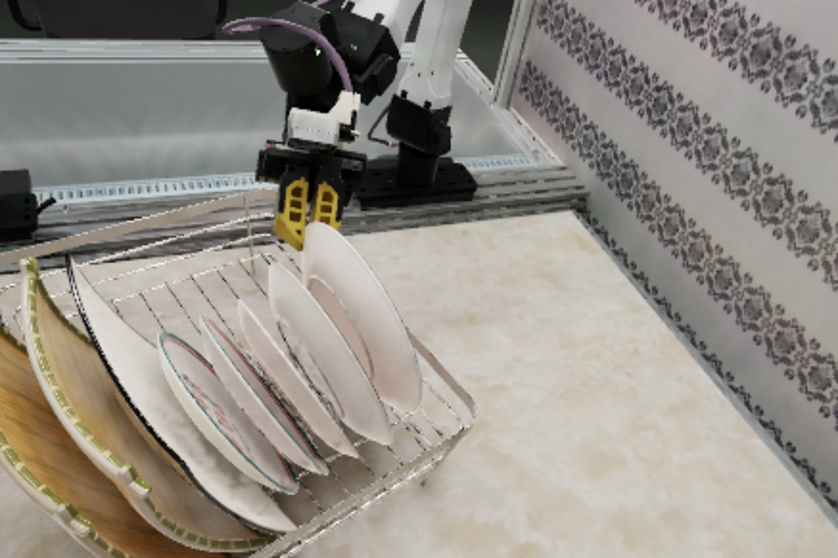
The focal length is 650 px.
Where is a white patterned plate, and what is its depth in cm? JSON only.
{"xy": [300, 323], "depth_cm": 53.6}
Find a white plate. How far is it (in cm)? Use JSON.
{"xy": [238, 384], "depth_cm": 49.7}
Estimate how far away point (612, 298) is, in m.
0.924
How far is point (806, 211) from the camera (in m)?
0.764
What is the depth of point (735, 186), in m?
0.850
